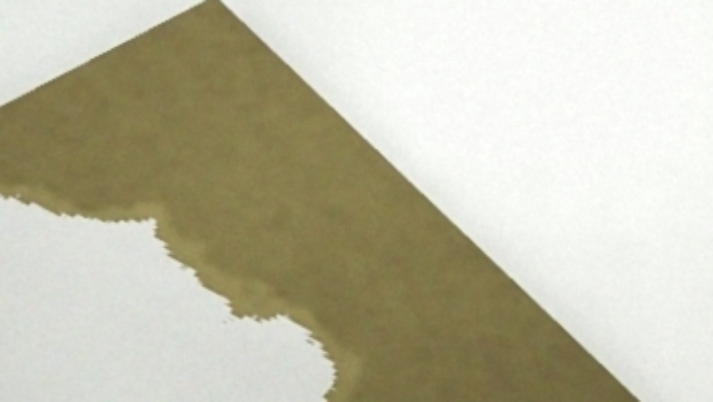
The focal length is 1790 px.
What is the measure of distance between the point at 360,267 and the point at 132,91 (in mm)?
45

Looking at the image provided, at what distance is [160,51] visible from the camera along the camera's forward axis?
0.25 meters

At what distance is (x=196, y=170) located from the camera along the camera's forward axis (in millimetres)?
238

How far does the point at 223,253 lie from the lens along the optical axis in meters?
0.23

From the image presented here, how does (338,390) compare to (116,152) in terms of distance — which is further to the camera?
(116,152)

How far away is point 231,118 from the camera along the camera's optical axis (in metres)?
0.24

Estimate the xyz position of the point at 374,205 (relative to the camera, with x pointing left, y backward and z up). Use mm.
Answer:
(-2, -234, -1)

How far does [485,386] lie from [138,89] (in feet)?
0.22

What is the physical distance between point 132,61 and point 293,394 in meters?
0.06

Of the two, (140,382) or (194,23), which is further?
(194,23)

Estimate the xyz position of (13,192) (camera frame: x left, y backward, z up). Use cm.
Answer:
(4.6, -23.6, 0.1)

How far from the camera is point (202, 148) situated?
24.1cm

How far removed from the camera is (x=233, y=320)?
22.2cm

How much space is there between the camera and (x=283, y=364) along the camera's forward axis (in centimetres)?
21.8

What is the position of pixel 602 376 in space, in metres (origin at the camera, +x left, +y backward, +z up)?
(-0.029, -0.216, -0.021)

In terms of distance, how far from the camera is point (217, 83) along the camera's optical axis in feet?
0.82

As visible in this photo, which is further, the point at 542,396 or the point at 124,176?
the point at 124,176

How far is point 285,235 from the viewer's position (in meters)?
0.23

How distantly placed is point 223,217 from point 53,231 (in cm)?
2.2

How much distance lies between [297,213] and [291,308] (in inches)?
0.61
